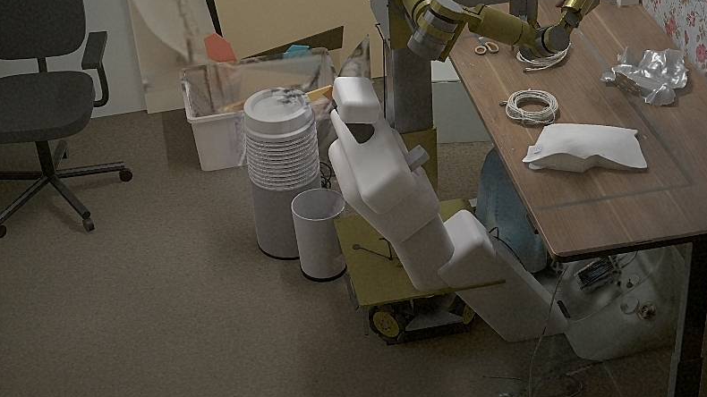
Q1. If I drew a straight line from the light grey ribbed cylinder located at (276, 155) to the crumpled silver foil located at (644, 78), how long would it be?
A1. 1.33 metres.

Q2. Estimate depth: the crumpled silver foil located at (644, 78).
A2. 4.09 metres.

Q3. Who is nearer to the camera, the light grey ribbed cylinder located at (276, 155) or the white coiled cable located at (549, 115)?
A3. The white coiled cable.

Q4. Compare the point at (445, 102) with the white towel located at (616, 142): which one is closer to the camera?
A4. The white towel located at (616, 142).

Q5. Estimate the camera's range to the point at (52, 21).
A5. 5.12 metres.

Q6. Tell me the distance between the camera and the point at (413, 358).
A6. 4.41 metres.

